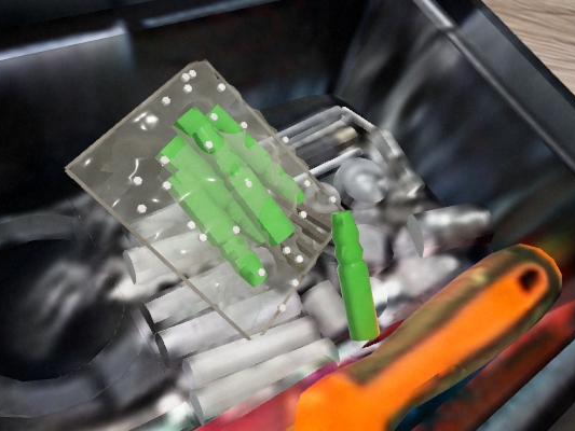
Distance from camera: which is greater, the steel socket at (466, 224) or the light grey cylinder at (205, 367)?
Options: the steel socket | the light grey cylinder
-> the steel socket
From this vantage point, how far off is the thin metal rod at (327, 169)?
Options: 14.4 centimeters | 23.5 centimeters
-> 14.4 centimeters
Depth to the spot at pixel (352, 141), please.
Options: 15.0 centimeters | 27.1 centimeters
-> 15.0 centimeters
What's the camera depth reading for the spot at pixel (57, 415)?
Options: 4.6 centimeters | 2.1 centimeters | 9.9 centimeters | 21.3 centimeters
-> 9.9 centimeters
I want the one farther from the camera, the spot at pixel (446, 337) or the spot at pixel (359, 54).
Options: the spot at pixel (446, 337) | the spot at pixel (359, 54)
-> the spot at pixel (359, 54)
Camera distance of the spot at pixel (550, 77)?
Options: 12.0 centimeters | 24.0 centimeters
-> 12.0 centimeters
